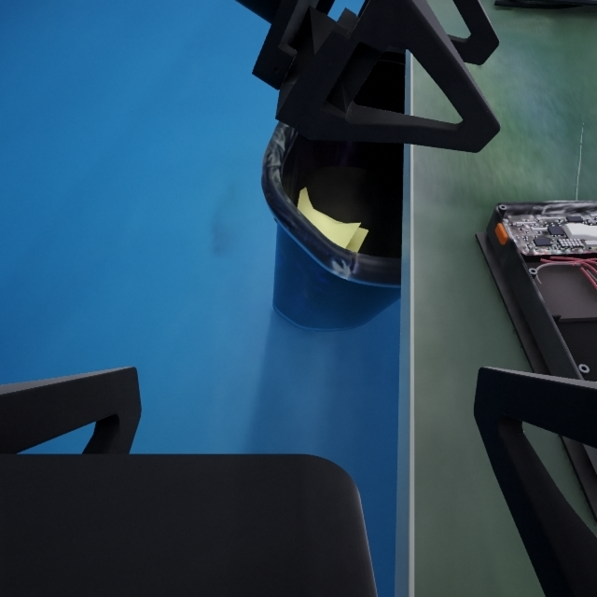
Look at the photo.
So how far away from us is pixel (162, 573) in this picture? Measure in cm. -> Around 3.3 cm
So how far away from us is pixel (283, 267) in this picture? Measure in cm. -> Around 84.9 cm
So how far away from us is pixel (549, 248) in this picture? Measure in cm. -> Around 25.2 cm
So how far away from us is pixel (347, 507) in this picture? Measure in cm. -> Around 3.9 cm
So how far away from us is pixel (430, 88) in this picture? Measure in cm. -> Around 41.4 cm
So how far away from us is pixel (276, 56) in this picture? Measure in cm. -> Around 19.3 cm
